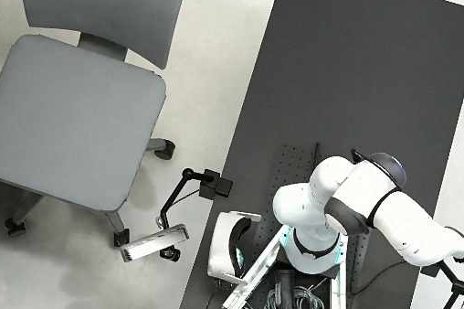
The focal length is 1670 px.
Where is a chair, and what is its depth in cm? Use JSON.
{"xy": [118, 5], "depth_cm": 473.0}
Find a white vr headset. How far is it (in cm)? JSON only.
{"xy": [226, 245], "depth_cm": 434.8}
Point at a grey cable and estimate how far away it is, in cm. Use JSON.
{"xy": [300, 290], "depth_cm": 445.6}
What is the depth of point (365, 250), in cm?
454.7
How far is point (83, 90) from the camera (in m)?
4.869
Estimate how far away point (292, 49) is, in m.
4.759
